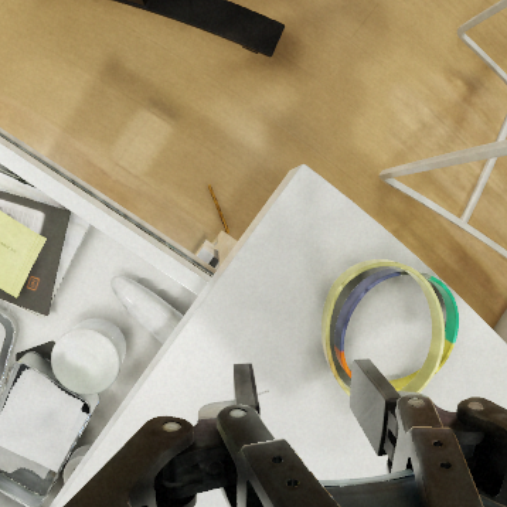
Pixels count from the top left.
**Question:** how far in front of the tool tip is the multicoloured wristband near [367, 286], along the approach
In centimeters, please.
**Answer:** Around 3.7cm

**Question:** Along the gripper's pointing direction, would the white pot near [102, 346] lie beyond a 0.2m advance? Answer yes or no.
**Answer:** No

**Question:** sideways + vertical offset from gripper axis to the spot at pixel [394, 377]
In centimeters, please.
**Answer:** Right 6.3cm and down 2.1cm

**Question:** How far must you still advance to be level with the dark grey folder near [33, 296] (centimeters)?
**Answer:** Around 18.0cm

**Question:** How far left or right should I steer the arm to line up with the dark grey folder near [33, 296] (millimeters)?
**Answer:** Left 187mm

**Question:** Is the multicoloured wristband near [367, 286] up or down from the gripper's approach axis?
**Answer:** Up

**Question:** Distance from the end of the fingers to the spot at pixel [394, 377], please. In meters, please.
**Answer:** Around 0.081m

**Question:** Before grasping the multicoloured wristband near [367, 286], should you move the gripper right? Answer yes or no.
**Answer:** Yes

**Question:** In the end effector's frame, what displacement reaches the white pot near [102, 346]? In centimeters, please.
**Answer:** Left 11.9cm, down 3.8cm and forward 14.6cm

